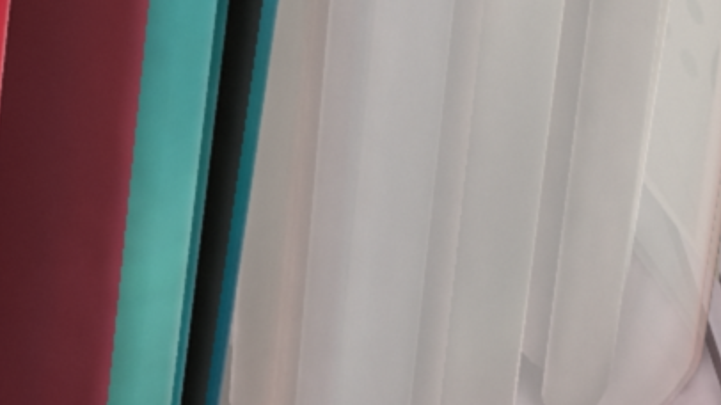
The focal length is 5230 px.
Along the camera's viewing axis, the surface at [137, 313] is 56.0 centimetres out.
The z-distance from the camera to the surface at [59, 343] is 57.0 centimetres.
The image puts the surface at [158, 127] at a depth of 54.3 centimetres.
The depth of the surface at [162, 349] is 56.7 centimetres.
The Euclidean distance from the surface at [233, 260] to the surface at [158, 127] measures 3.2 centimetres.
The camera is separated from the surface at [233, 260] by 57.1 centimetres.
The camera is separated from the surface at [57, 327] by 56.9 centimetres.
